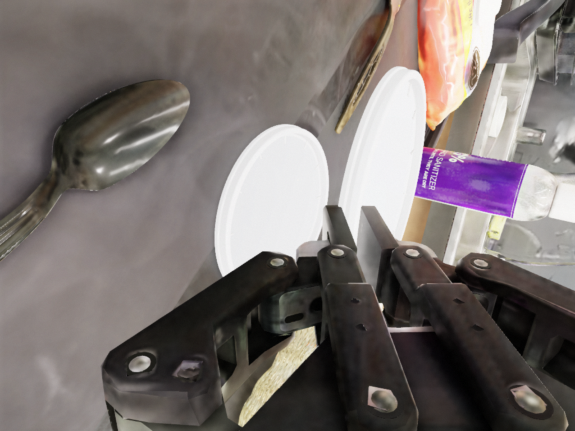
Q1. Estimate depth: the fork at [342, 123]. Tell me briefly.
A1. It's roughly 32.3 centimeters from the lens.

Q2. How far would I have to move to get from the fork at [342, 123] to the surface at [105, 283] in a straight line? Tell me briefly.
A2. ~21.4 centimeters

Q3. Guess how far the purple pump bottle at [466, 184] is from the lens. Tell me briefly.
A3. Maybe 33.1 centimeters.

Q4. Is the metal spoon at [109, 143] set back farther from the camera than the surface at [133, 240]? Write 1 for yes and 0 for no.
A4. 0

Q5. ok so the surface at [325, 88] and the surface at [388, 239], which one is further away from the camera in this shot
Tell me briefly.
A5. The surface at [325, 88] sits farther back.

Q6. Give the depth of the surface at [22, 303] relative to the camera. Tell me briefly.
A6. The surface at [22, 303] sits about 15.5 centimeters away.

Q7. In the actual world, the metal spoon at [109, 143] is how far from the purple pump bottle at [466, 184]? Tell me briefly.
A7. I get 27.2 centimeters.

